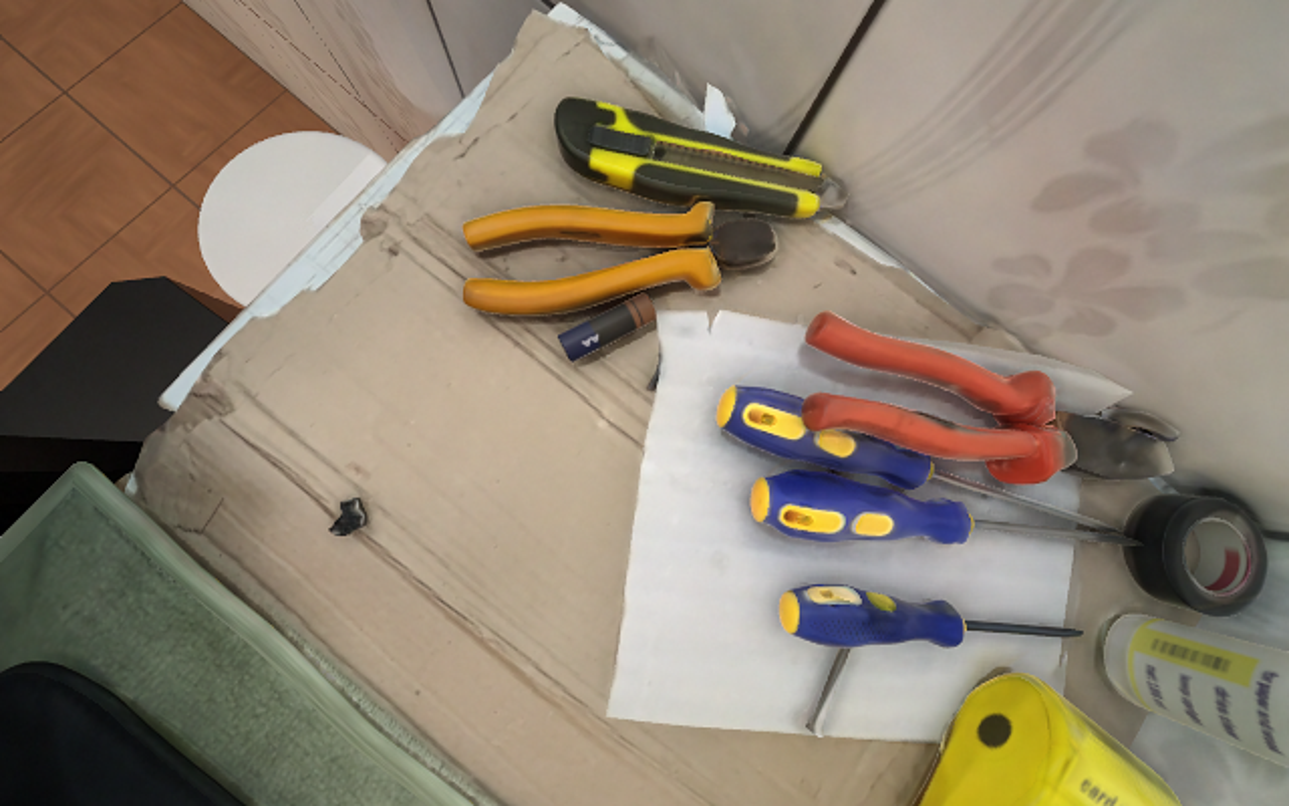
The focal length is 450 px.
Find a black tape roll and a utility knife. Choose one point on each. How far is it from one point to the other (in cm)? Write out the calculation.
Black tape roll: pixel (1235, 589), depth ≈ 23.2 cm
Utility knife: pixel (635, 148), depth ≈ 23.2 cm
Difference across the image ≈ 38.5 cm
Depth difference = 23.2 - 23.2 = 0.0 cm
Straight-line distance = √(difference across the image² + depth difference²) = √(38.5² + 0.0²) = 38.5 cm
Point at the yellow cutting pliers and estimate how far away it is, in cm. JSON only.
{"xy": [568, 224], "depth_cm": 22.6}
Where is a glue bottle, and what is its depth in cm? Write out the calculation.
Location: (1187, 669)
Edges: (1190, 726), (1215, 632)
Size in the image = √((1215 - 1190)² + (726 - 632)²) = 97 px
True size ≈ 4.4 cm
Distance from the camera = focal length · true size / size in the image = 450 · 4.4 / 97 = 20.4 cm
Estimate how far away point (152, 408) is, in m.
0.792
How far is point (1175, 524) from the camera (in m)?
0.233
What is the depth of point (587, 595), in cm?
22.0
